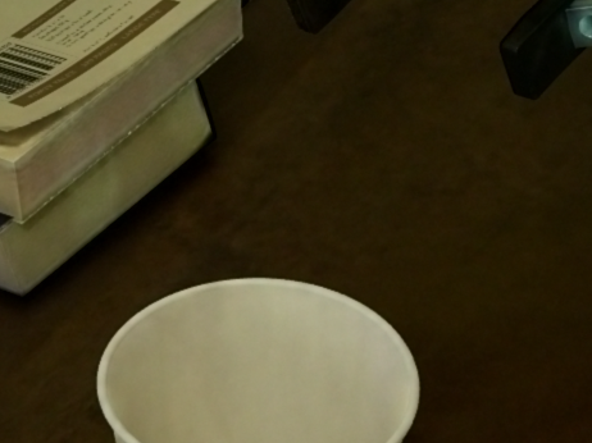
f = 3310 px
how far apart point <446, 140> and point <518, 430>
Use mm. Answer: 152 mm.
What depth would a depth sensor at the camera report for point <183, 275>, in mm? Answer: 1118 mm.
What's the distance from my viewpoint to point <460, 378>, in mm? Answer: 1080 mm.
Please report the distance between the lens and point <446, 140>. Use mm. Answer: 1178 mm.
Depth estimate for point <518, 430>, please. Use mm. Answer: 1062 mm.
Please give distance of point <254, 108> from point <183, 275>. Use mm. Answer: 96 mm.
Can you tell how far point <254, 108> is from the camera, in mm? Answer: 1190 mm.
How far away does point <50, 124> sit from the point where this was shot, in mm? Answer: 1088 mm.
